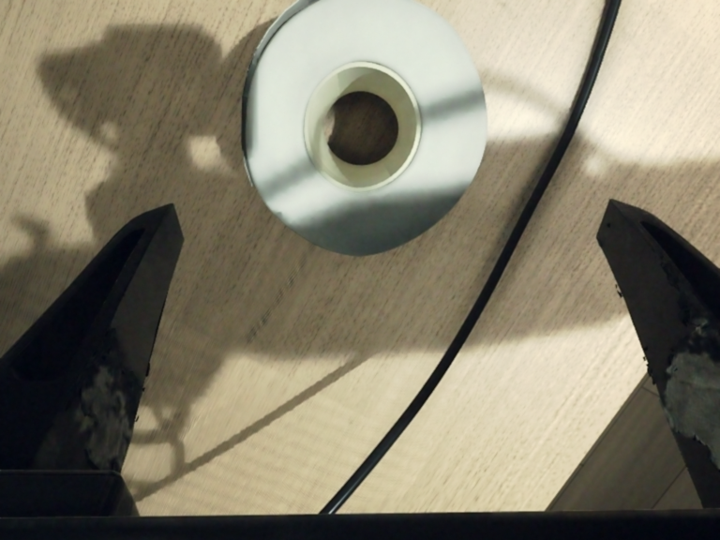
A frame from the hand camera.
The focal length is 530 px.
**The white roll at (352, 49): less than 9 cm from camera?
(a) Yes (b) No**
b

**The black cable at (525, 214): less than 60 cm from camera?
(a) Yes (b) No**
a

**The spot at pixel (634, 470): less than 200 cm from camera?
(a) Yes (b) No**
a

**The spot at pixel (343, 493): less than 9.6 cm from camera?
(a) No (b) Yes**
a

